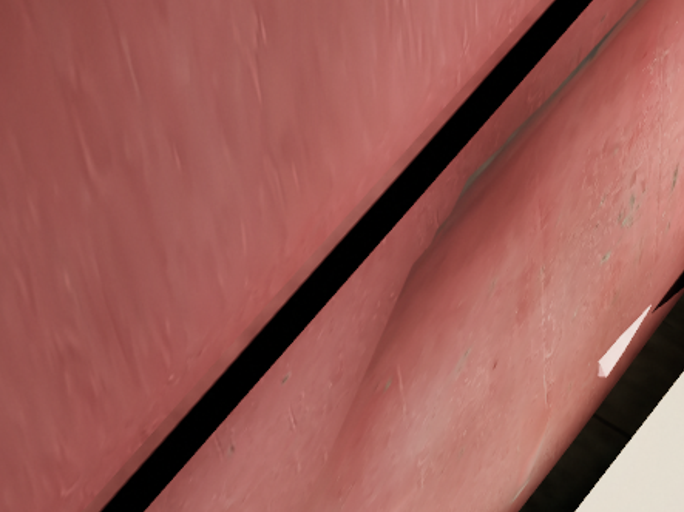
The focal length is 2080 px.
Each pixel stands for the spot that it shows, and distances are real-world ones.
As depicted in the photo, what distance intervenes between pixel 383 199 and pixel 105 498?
25.4 centimetres

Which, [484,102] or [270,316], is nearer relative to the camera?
[270,316]

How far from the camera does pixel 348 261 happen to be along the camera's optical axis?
4.210 feet

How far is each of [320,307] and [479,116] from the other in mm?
168

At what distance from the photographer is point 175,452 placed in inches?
47.92

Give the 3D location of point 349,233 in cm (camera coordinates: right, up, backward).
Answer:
(0.5, 1.4, -126.4)

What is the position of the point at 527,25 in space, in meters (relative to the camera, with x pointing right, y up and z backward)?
(0.119, 0.149, -1.337)

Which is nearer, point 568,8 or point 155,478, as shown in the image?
point 155,478

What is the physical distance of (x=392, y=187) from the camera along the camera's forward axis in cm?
128.2

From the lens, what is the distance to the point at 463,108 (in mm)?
1311

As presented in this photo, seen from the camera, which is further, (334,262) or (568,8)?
(568,8)

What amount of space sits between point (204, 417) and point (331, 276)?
0.120 m

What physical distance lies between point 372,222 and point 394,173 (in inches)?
1.31

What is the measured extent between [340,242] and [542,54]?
21.6 centimetres

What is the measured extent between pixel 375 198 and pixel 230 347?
0.437 feet

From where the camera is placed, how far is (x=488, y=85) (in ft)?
4.348

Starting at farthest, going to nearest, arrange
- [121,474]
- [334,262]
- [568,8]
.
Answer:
[568,8] → [334,262] → [121,474]

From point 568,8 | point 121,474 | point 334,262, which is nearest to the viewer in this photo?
point 121,474

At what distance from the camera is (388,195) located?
4.207ft

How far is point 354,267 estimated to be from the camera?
1296 millimetres

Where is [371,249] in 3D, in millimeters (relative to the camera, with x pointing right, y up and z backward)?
(18, 4, -1303)

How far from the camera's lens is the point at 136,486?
1.197 meters

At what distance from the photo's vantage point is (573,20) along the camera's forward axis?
138.9 centimetres
